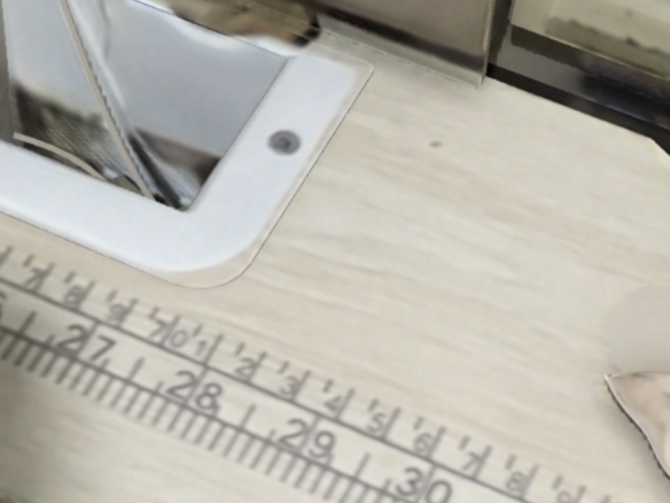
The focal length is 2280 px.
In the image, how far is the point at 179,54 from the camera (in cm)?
52.6

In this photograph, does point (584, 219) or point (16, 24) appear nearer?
point (584, 219)

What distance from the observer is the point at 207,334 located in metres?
0.468

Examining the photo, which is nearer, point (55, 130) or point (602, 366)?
point (602, 366)

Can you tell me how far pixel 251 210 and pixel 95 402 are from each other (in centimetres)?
5.7

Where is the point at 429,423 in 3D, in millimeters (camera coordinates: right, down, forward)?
(19, 34, 457)

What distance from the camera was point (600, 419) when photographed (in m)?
0.458

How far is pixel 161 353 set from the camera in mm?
465

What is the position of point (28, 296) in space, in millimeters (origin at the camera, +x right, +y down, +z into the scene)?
(-64, 9, 473)

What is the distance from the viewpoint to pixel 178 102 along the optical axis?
535 millimetres

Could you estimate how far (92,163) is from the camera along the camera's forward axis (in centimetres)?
56.4

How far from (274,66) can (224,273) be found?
0.062m

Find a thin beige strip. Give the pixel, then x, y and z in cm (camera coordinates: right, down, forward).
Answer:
[84,167], at (-6.2, -2.1, 55.9)

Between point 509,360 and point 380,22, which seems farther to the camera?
point 380,22

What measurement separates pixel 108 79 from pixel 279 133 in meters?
0.061

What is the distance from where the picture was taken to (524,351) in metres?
0.467

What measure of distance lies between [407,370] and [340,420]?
1.8cm

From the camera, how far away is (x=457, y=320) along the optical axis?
471 mm
